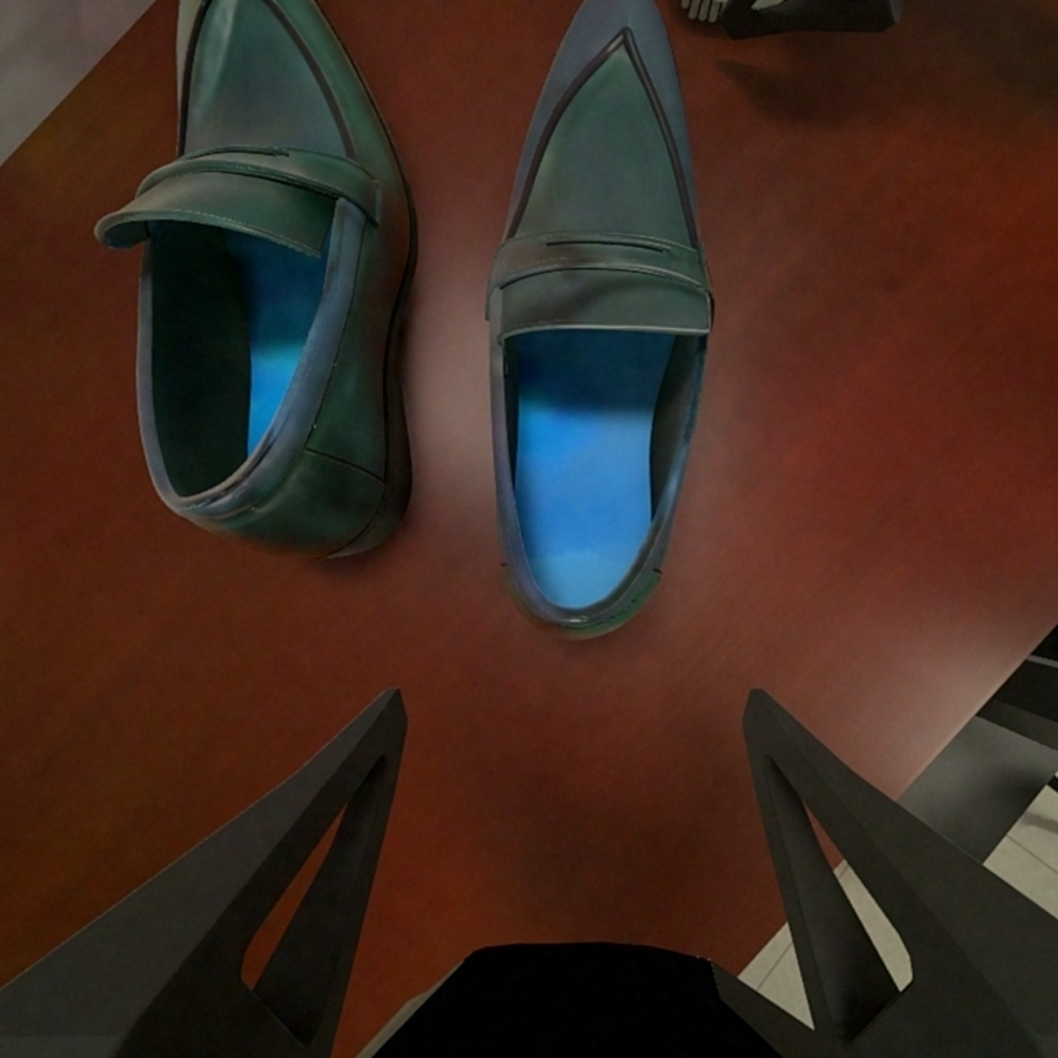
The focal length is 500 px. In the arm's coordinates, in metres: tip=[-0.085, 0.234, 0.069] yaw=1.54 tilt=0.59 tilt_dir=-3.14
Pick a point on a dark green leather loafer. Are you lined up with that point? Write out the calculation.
Dark green leather loafer: pixel (586, 488)
Spot straight below the gripper: (579, 639)
Error right in the picture ≈ 0.003 m
Error up in the picture ≈ 0.068 m
Picture right, in the arm's axes = (cos(yaw), sin(yaw)) = (cos(1.54), sin(1.54)) = (0.031, 1.000)
Picture up, in the arm's axes = (-sin(yaw), cos(yaw)) = (-1.000, 0.031)
Move = error right × picture right + error up × picture up = 0.003 × (0.031, 1.000) + 0.068 × (-1.000, 0.031) = (-0.068, 0.005) m
Target = tip + move = (-0.085, 0.234) + (-0.068, 0.005) = (-0.153, 0.239) m
Length of the move = √((-0.068)² + 0.005²) = 0.068 m
Lined up (within 0.02 m)? 0.068 ≥ 0.02, so no
